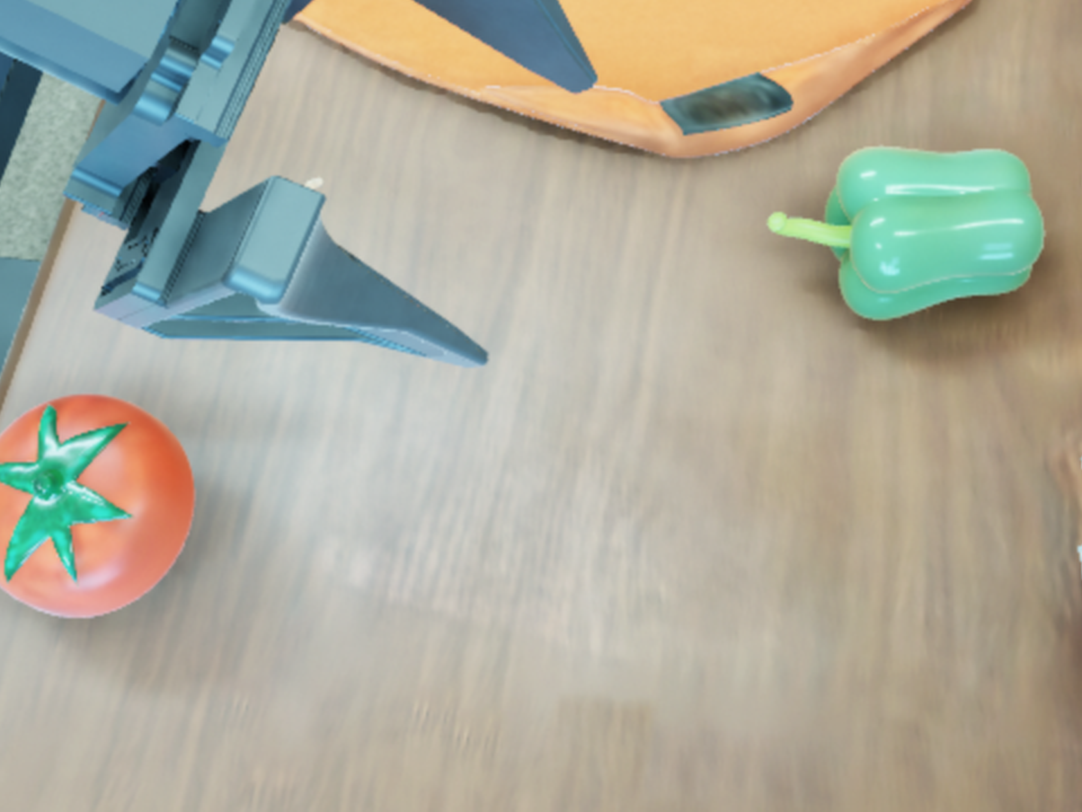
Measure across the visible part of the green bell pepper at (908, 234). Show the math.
Real size ≈ 4.8 cm
Edge pixels: (888, 146), (925, 308)
Size in pixels = √((925 − 888)² + (308 − 146)²) = 166 px
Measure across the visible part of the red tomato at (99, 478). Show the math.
Real size ≈ 5.7 cm
Edge pixels: (19, 599), (145, 410)
Size in pixels = √((145 − 19)² + (599 − 410)²) = 227 px
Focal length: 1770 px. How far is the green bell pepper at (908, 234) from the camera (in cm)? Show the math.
Distance from the camera = focal length × real size ÷ size in pixels = 1770 × 4.8 ÷ 166 = 51.2 cm
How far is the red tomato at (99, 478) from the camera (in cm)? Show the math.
Distance from the camera = focal length × real size ÷ size in pixels = 1770 × 5.7 ÷ 227 = 44.4 cm
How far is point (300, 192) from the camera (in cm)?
30.3
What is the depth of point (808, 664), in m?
0.47
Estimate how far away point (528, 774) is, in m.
0.46
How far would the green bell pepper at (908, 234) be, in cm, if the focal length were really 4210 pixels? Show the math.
Distance from the camera = focal length × real size ÷ size in pixels = 4210 × 4.8 ÷ 166 = 121.7 cm
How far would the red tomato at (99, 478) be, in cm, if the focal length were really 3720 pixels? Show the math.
Distance from the camera = focal length × real size ÷ size in pixels = 3720 × 5.7 ÷ 227 = 93.4 cm
